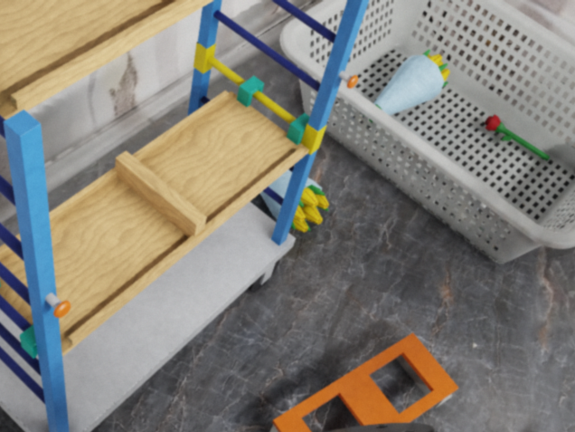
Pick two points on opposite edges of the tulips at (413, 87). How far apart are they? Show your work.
Physical size ≈ 8.6 cm
Edge pixels: (394, 113), (439, 54)
Size in the image = √((439 - 394)² + (113 - 54)²) = 74 px
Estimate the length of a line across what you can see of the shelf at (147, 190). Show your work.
Physical size ≈ 8.1 cm
Edge pixels: (119, 155), (194, 247)
Size in the image = √((194 - 119)² + (247 - 155)²) = 119 px
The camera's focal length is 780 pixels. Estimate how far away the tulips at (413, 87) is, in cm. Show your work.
Distance = focal length × physical size / size in the image = 780 × 8.6 / 74 = 90.6 cm
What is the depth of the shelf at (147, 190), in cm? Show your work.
Distance = focal length × physical size / size in the image = 780 × 8.1 / 119 = 53.1 cm
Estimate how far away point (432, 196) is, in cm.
79.4
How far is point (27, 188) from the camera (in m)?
0.317
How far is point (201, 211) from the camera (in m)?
0.536
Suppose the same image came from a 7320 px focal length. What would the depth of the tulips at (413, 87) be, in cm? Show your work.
Distance = focal length × physical size / size in the image = 7320 × 8.6 / 74 = 850.7 cm
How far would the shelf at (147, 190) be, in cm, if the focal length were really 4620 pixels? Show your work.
Distance = focal length × physical size / size in the image = 4620 × 8.1 / 119 = 314.5 cm
